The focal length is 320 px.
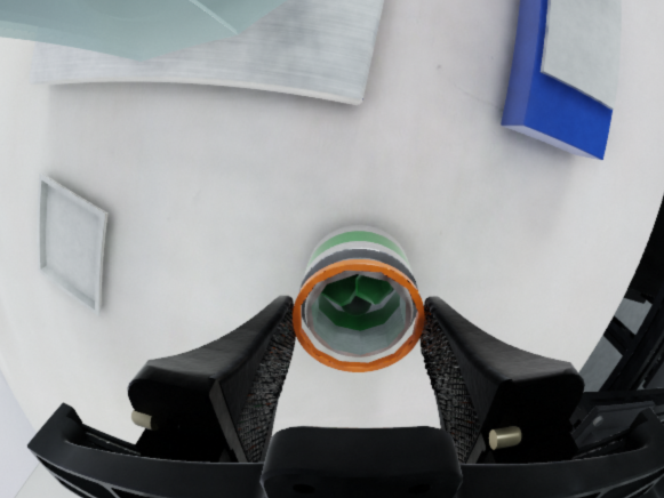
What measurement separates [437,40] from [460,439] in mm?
158

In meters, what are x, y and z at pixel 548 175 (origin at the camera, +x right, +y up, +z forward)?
(0.115, 0.038, 0.139)

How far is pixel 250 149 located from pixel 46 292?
233 mm

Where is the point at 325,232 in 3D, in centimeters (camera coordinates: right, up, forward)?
(-0.3, 0.8, 15.9)

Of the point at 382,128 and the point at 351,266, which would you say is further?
the point at 382,128

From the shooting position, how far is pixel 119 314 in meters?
0.193

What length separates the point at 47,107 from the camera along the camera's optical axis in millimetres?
141

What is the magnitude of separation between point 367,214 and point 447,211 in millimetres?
40

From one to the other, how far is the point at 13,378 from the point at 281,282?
494mm

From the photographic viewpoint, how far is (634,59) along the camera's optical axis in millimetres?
105

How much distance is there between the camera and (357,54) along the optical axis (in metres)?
0.108

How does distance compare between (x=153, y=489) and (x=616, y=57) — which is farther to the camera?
(x=616, y=57)

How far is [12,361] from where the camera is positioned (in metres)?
0.256

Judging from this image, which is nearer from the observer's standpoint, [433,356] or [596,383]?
[433,356]

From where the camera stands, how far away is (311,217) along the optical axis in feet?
0.516

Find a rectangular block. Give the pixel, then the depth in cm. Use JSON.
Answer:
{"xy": [560, 101], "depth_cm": 10.3}

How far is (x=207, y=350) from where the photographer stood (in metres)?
0.075

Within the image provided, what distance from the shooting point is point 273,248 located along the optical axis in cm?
16.5

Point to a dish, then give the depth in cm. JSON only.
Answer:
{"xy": [61, 235], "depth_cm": 17.1}

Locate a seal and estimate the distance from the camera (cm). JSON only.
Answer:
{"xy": [335, 364], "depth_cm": 12.9}
